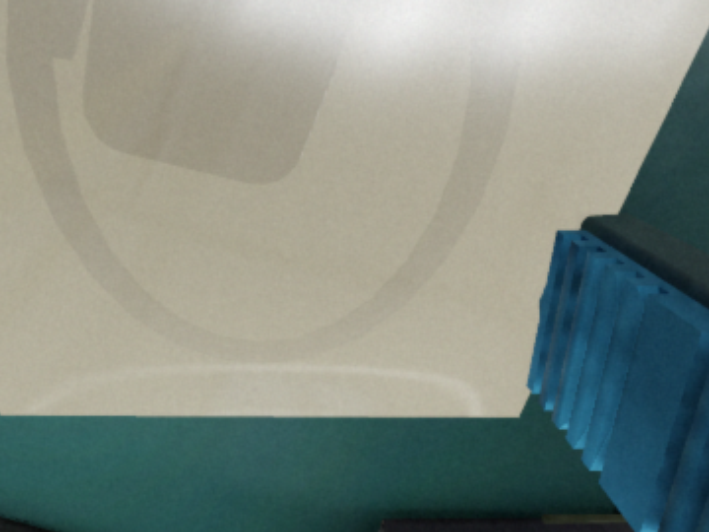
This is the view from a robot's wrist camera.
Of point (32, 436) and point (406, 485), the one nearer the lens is point (32, 436).
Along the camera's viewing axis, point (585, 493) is 15 cm out.
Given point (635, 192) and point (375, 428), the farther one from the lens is point (375, 428).
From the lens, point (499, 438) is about 13 cm away.
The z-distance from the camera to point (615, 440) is 7 cm.
